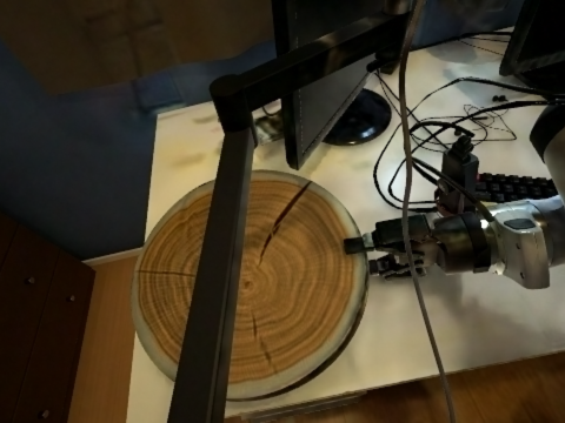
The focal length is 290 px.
**Question:** I need to know: is the point at <240, 147> nearer the camera than the point at <438, 118> is?
Options: No | Yes
**Answer:** Yes

**Question:** Estimate depth: the point at <121, 374>.
Options: 111.1 centimetres | 163.7 centimetres
**Answer:** 111.1 centimetres

**Question:** How far away from the viewer does the point at <17, 45> sit?
Options: 27.3 centimetres | 57.5 centimetres
**Answer:** 57.5 centimetres

**Question:** The point at <562, 370> — depth?
Options: 46.9 centimetres | 100.1 centimetres | 68.5 centimetres | 32.1 centimetres
**Answer:** 100.1 centimetres

